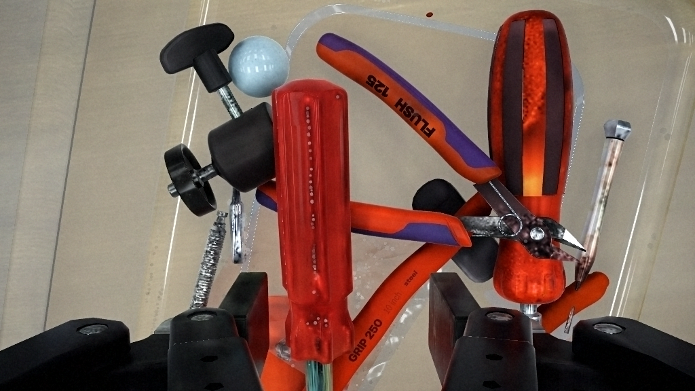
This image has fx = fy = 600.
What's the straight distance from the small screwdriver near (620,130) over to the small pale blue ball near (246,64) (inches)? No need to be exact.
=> 6 inches
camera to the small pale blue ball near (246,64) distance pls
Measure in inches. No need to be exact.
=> 9 inches
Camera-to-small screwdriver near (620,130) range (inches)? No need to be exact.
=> 10 inches
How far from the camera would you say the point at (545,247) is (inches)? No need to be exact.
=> 9 inches
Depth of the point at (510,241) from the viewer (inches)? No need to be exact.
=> 9 inches
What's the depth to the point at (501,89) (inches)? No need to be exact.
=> 9 inches
